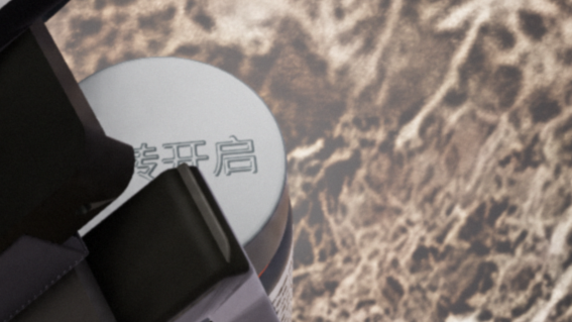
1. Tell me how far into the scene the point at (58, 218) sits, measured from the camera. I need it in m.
Depth: 0.312 metres.
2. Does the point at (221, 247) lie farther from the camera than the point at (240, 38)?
Nope
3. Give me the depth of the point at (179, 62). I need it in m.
Somewhere near 0.437 metres.
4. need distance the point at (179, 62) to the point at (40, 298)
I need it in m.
It comes to 0.117 metres.
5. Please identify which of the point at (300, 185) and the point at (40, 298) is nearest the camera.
The point at (40, 298), by the look of it.
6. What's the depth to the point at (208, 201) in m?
0.328 metres or so.
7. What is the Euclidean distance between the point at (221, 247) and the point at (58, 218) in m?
That's roughly 0.026 metres.
